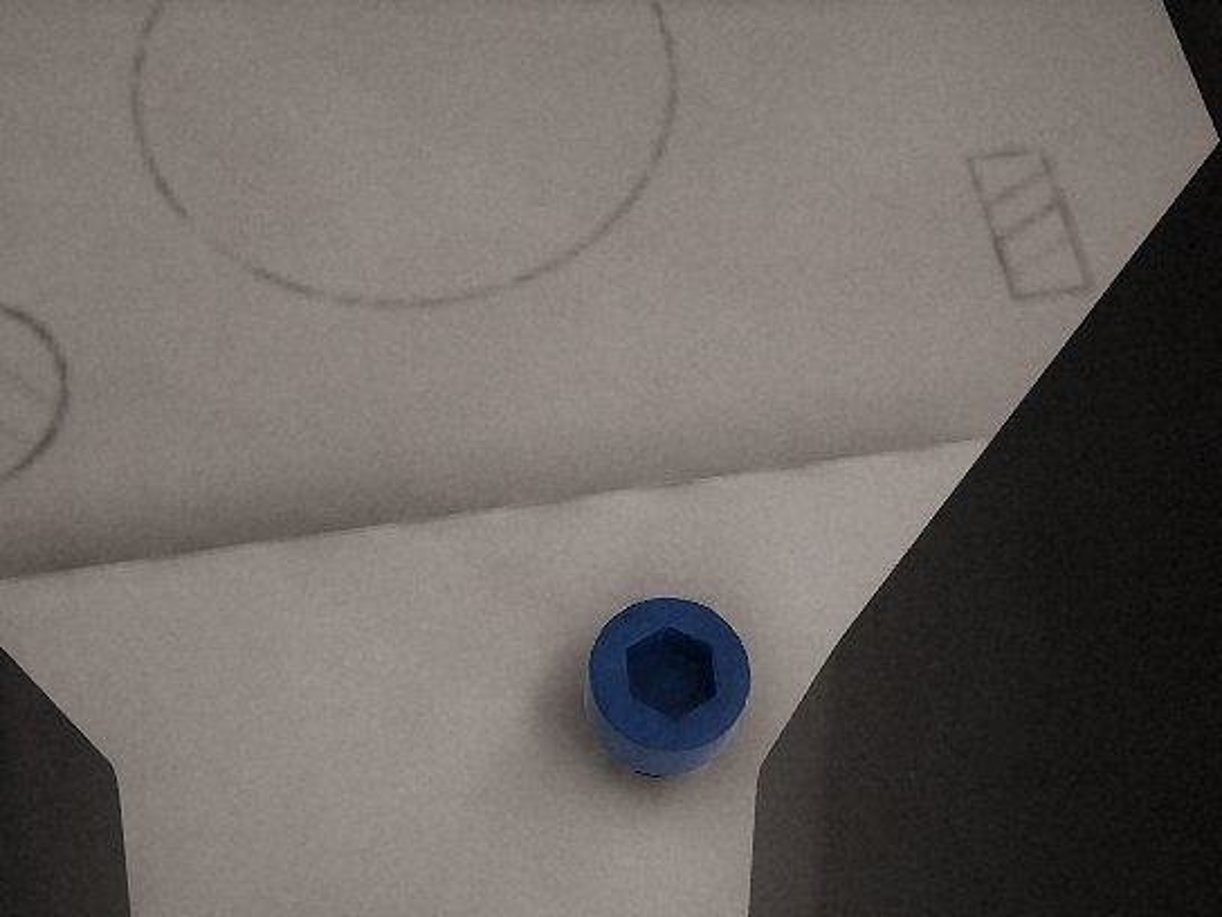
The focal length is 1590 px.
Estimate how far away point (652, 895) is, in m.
0.131
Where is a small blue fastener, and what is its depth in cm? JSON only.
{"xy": [661, 718], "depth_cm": 12.2}
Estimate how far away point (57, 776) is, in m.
0.064
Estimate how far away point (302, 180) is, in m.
0.176
